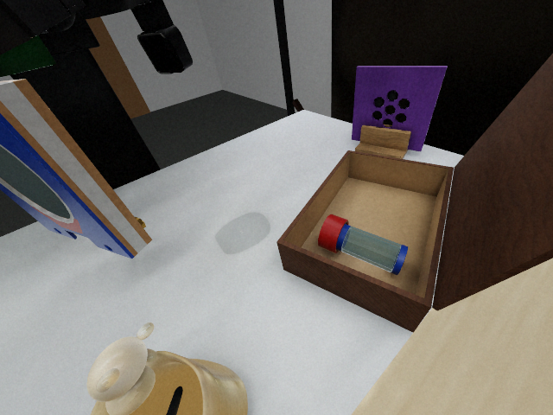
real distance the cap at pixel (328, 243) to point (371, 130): 266 mm
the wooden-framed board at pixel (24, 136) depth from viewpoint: 146 mm
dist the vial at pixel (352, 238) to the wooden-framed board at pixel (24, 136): 257 mm
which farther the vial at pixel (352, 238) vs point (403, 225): Point (403, 225)
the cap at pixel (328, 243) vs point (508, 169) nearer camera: Point (508, 169)
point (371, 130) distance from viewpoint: 390 mm
